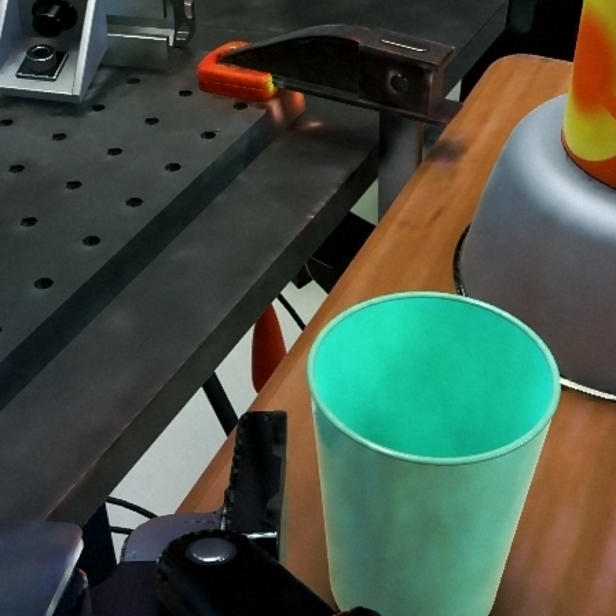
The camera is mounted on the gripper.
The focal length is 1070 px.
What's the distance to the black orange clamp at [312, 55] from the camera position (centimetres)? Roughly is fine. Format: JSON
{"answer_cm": 41}

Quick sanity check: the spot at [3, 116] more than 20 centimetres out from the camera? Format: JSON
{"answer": true}

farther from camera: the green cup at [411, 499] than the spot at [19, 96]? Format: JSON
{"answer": false}

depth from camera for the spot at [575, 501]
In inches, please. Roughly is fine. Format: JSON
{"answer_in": 11}

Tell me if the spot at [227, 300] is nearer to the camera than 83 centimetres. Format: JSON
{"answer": true}

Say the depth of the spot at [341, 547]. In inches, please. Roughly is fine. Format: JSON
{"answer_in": 9}

